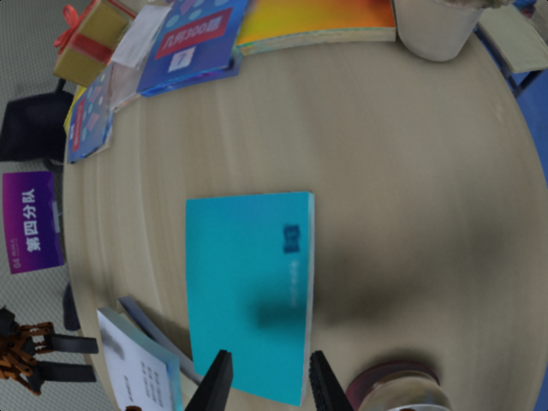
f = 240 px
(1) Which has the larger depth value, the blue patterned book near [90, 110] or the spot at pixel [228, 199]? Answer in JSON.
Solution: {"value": "blue patterned book near [90, 110]"}
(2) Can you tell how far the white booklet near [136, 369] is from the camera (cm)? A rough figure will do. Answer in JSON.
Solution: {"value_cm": 19}
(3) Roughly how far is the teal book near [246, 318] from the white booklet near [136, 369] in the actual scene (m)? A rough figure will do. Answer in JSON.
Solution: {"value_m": 0.16}
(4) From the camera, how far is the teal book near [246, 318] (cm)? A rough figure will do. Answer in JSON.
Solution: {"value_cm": 19}
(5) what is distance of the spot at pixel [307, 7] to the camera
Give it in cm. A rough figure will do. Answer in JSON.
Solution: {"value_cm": 18}
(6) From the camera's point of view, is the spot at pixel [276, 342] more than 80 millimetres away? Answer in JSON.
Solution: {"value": true}
